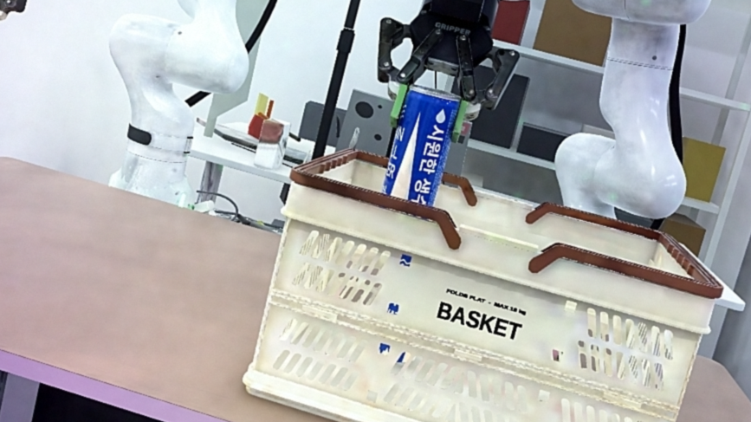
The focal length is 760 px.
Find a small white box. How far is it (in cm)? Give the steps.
Pixel: (268, 151)
Endpoints: (266, 167), (278, 119)
Size in pixels = √((278 − 266)² + (167 − 119)²) = 49 px
Physical size ≈ 12.1 cm
Distance = focal length × physical size / size in pixels = 760 × 12.1 / 49 = 187.7 cm
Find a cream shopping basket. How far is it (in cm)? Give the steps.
Pixel: (481, 347)
Endpoints: (274, 266), (689, 375)
Size in pixels = √((689 − 274)² + (375 − 266)²) = 429 px
Physical size ≈ 36.7 cm
Distance = focal length × physical size / size in pixels = 760 × 36.7 / 429 = 65.0 cm
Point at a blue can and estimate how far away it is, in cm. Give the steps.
Pixel: (427, 138)
Endpoints: (395, 137), (448, 151)
Size in pixels = √((448 − 395)² + (151 − 137)²) = 55 px
Physical size ≈ 5.2 cm
Distance = focal length × physical size / size in pixels = 760 × 5.2 / 55 = 71.9 cm
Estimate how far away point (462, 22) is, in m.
0.750
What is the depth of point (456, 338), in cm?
66.4
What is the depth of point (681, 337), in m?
0.640
